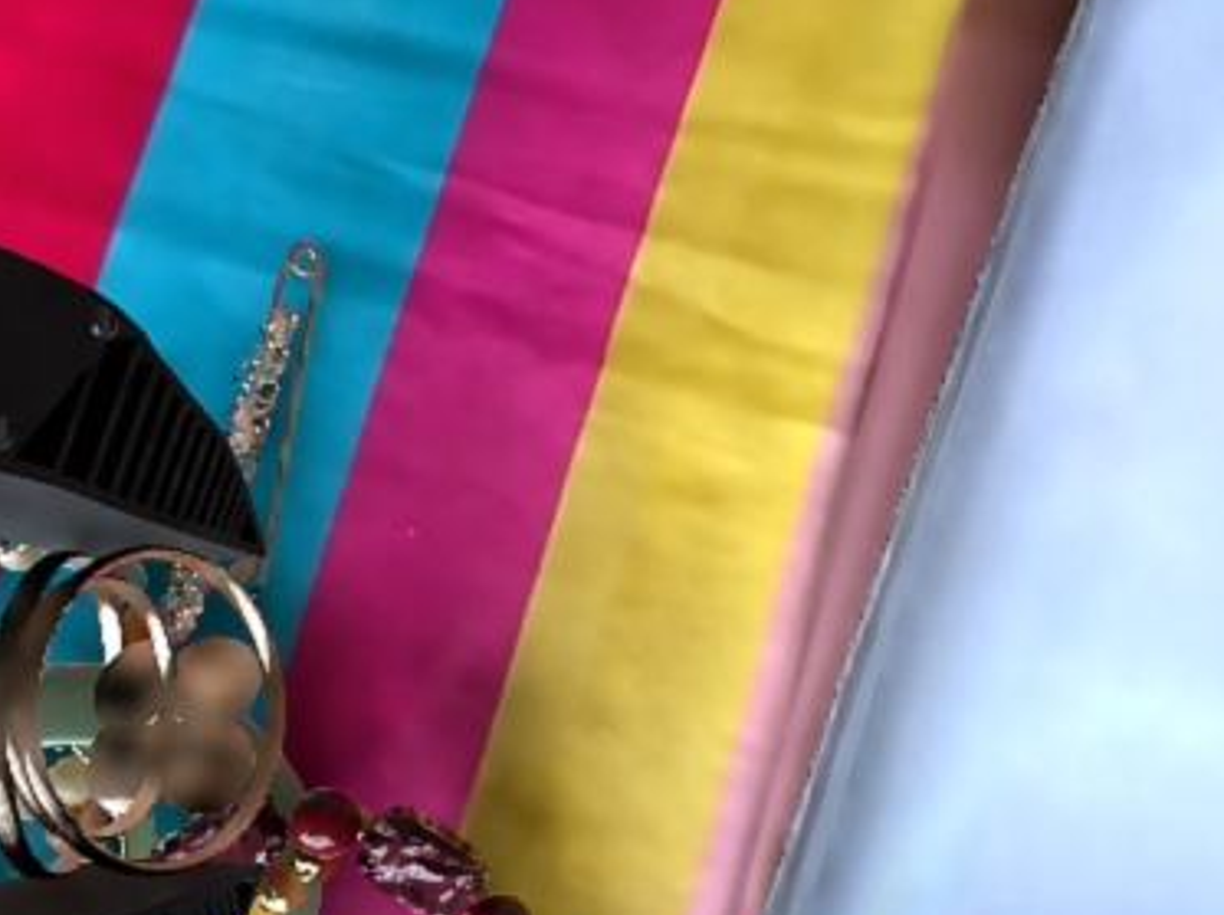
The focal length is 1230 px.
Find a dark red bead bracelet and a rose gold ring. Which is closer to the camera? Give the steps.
Dark red bead bracelet: pixel (408, 874), depth ≈ 21.7 cm
Rose gold ring: pixel (146, 752), depth ≈ 17.1 cm
Comparison: 17.1 < 21.7
Answer: rose gold ring
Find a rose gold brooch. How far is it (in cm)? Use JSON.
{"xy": [277, 336], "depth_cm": 25.0}
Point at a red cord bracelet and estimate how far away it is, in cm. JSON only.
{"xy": [296, 867], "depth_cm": 22.1}
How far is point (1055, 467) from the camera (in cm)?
23.6
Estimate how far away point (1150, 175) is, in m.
0.240
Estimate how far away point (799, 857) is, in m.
0.209
